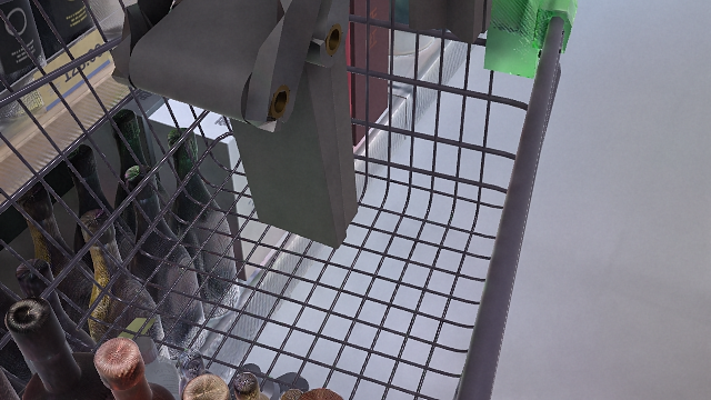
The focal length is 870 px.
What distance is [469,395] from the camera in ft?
0.90

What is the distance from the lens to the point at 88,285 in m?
1.06

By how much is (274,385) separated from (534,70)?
587 mm

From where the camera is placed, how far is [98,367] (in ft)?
1.71

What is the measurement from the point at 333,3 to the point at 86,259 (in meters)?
1.01

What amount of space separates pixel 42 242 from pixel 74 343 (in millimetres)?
132

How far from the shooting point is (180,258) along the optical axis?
3.548 feet

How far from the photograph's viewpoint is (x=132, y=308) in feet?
3.32

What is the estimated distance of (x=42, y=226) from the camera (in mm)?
991

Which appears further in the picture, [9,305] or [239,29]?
[9,305]

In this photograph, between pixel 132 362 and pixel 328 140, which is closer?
pixel 328 140

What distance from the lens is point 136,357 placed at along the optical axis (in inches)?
20.62

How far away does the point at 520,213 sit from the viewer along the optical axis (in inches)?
14.57

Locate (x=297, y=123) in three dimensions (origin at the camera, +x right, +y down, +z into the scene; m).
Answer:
(-0.012, -0.016, 0.179)

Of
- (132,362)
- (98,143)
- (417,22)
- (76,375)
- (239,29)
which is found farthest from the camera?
(98,143)

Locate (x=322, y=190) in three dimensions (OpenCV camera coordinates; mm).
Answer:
(-7, -2, 193)

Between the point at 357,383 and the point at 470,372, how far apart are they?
43.1cm

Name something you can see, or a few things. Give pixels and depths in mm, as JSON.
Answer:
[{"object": "reddish-brown bottle", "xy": [123, 359], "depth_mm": 522}, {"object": "grey wire shopping cart", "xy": [508, 42], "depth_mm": 680}]
